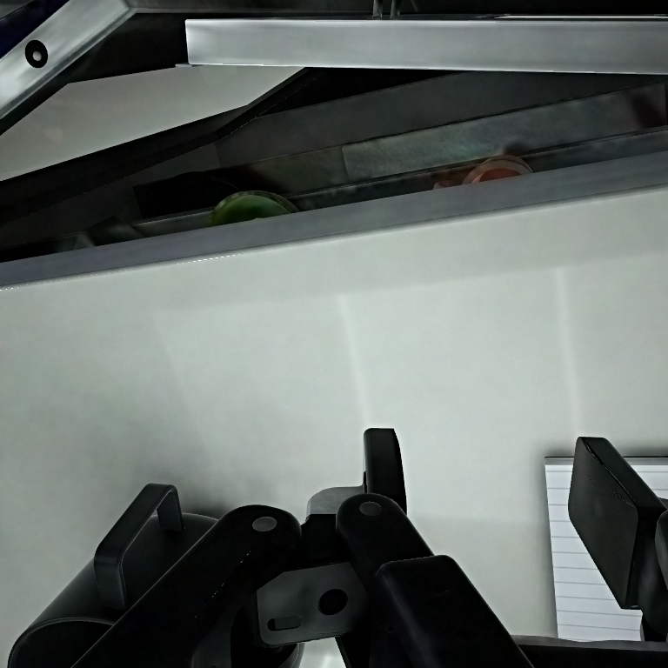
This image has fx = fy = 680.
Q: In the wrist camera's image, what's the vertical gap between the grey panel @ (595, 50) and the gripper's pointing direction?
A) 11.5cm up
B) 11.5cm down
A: A) 11.5cm up
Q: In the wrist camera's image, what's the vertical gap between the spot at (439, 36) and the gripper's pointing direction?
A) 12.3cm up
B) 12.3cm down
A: A) 12.3cm up
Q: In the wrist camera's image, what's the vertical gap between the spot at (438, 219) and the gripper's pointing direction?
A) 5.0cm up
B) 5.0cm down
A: A) 5.0cm up
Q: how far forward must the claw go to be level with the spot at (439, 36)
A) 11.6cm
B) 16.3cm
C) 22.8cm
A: B) 16.3cm
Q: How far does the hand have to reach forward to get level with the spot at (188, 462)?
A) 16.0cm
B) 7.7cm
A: A) 16.0cm
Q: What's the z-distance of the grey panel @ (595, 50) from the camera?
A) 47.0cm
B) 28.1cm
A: B) 28.1cm
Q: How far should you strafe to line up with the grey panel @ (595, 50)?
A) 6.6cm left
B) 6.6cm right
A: B) 6.6cm right
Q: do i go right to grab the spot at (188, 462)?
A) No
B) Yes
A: A) No
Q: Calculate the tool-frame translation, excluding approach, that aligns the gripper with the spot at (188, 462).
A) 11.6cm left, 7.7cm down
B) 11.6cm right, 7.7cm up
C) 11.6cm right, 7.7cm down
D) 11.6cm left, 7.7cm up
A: A) 11.6cm left, 7.7cm down
